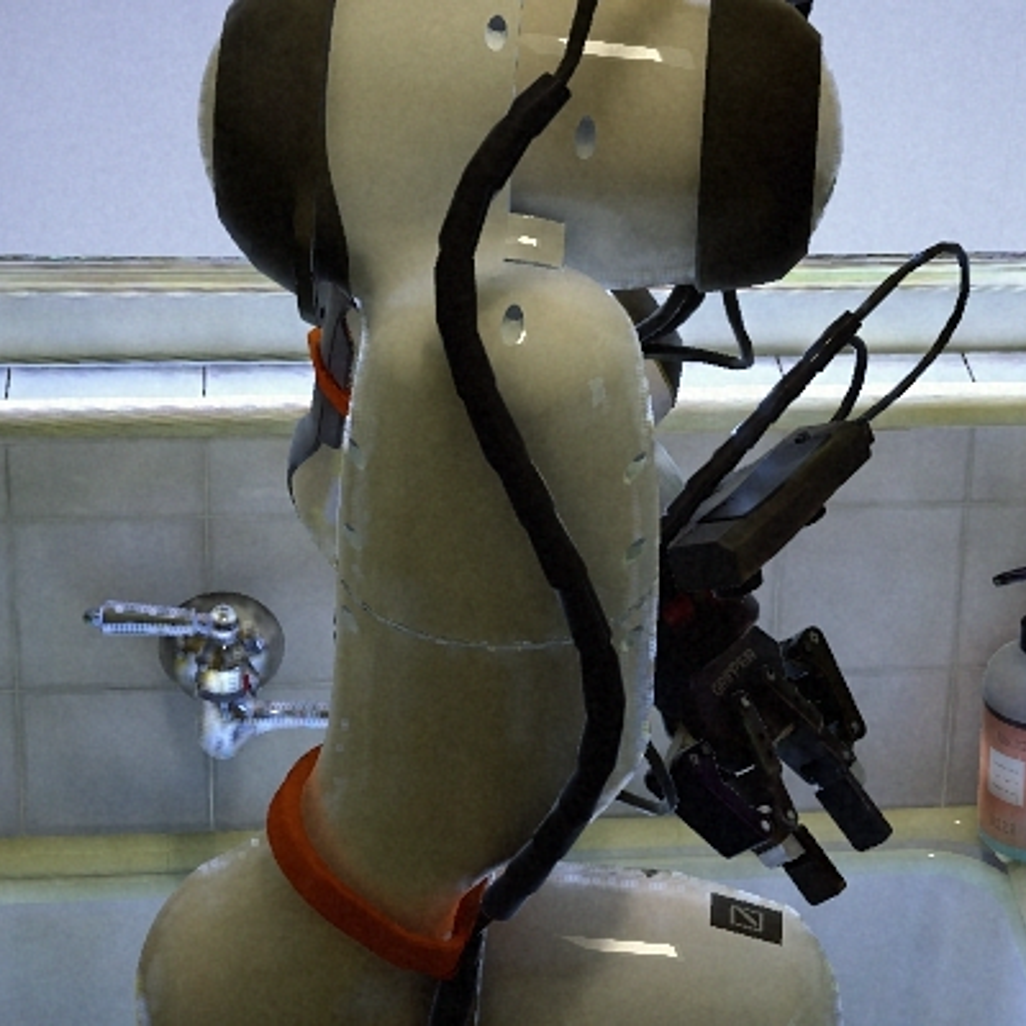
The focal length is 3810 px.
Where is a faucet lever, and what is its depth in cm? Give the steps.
Pixel: (147, 616)
Edge pixels: (82, 619), (240, 626)
Size in pixels = √((240 − 82)² + (626 − 619)²) = 158 px
True size ≈ 8.6 cm
Distance = focal length × true size / size in pixels = 3810 × 8.6 / 158 = 207.4 cm
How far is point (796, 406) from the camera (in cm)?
216.7
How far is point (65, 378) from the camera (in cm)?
215.6
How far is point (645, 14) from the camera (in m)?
1.267
